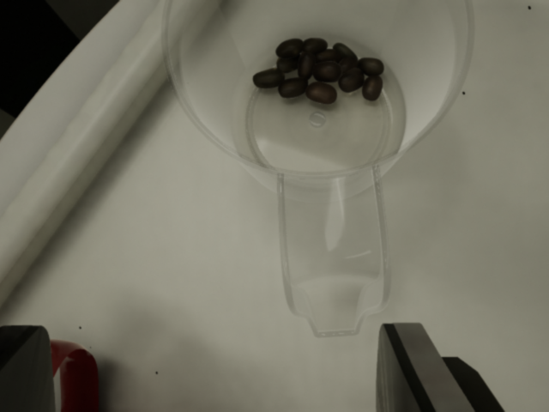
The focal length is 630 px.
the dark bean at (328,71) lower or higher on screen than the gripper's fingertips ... higher
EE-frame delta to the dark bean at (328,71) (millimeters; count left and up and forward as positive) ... -30, 46, 140
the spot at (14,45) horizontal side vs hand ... left
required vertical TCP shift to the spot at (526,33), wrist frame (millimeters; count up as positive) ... 60
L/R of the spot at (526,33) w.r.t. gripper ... right
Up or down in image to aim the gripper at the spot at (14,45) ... up
